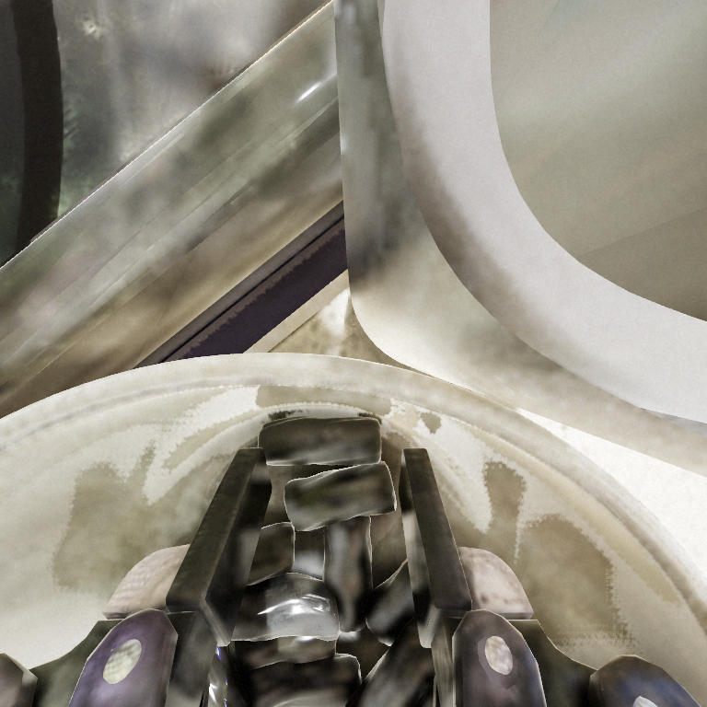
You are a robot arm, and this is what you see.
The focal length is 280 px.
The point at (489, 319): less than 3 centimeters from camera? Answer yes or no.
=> yes
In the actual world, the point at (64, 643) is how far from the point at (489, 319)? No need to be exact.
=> 13 centimeters
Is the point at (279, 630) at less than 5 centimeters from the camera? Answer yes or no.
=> no
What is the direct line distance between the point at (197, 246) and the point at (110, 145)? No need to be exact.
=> 4 centimeters
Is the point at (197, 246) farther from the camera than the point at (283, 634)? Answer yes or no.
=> no
